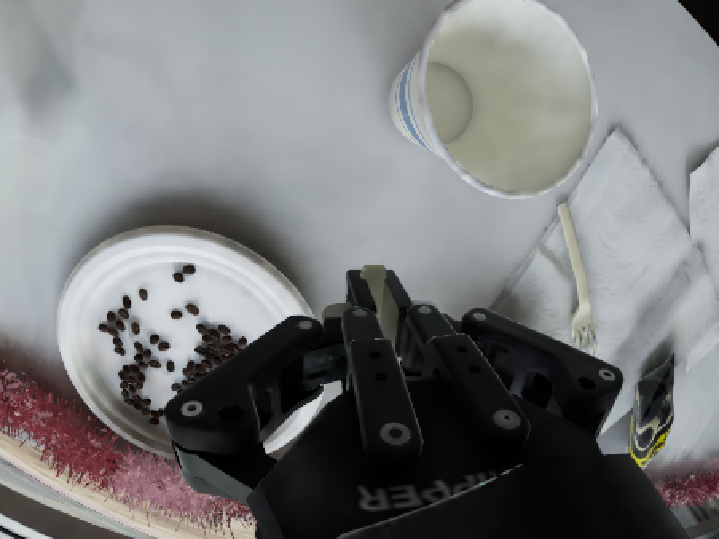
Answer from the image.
- Up or down in image to aim the gripper at the red tinsel garland at 61,434: down
- vertical aim offset for the white patterned paper cup, gripper frame (inches): 3.4 up
- end effector approach distance the black yellow chip bag at 656,418 (inches): 1.1
- fingertips to the cream fork (inches): 8.7 to the right; 2.9 down; 3.5 forward
